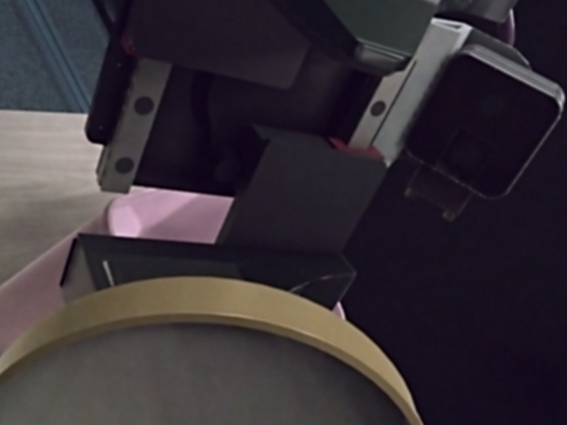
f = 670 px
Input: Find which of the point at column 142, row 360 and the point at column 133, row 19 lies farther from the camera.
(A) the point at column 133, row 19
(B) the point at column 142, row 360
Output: A
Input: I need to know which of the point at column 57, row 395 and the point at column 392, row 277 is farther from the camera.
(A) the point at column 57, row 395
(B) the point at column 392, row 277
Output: B
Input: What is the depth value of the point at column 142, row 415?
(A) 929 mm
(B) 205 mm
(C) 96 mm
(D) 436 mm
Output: C
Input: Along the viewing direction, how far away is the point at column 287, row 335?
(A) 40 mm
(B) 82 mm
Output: B
